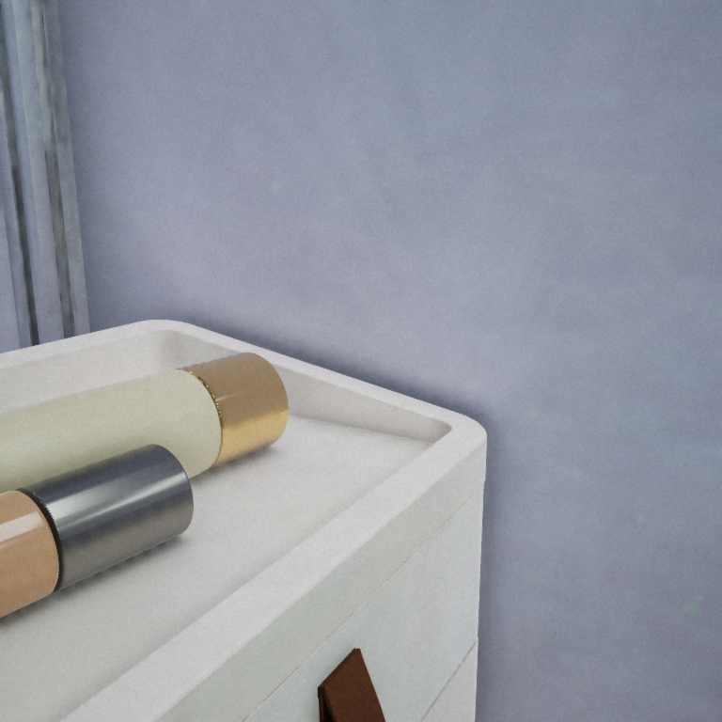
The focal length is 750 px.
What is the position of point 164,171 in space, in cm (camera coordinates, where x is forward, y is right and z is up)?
(40.6, -10.6, 10.2)

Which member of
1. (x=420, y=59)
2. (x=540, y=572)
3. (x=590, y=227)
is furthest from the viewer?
(x=540, y=572)

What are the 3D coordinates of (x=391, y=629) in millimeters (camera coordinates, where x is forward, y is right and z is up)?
(255, 10, -91)

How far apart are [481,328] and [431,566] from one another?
0.108 m

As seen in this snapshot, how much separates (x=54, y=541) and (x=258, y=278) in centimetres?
21.1

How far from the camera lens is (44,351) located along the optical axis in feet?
1.115

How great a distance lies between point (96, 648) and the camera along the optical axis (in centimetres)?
19.0

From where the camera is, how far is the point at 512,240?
31.5 cm

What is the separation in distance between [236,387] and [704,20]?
0.704ft

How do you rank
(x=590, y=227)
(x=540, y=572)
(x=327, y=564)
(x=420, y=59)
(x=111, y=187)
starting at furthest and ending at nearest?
(x=111, y=187) → (x=540, y=572) → (x=420, y=59) → (x=590, y=227) → (x=327, y=564)

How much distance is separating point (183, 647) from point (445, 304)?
20.3 cm

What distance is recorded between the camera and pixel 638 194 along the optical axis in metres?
0.286

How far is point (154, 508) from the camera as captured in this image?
226 mm

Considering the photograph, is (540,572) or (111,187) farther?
(111,187)

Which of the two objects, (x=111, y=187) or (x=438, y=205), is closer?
(x=438, y=205)

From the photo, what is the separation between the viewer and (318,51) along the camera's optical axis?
34.3cm

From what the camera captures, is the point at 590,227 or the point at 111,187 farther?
the point at 111,187

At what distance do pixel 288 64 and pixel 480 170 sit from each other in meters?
0.109

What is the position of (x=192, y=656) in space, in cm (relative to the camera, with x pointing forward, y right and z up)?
(17.2, -3.9, -6.8)

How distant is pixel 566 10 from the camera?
0.285 meters

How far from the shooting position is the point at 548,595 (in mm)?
343

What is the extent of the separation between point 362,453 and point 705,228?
6.29 inches

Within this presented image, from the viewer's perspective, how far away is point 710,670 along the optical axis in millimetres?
312
